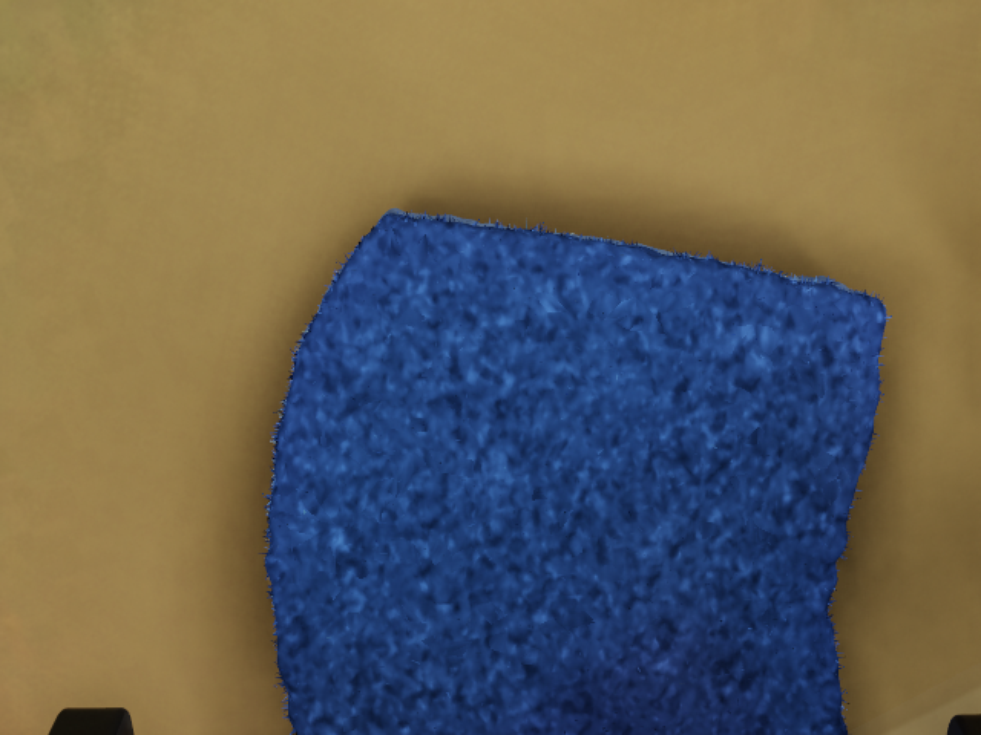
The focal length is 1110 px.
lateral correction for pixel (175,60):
Left.
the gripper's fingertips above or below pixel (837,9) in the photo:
Below.
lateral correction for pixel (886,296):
Right.
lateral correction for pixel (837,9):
Right.
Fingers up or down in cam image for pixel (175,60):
Up.
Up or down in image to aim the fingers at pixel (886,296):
Up.
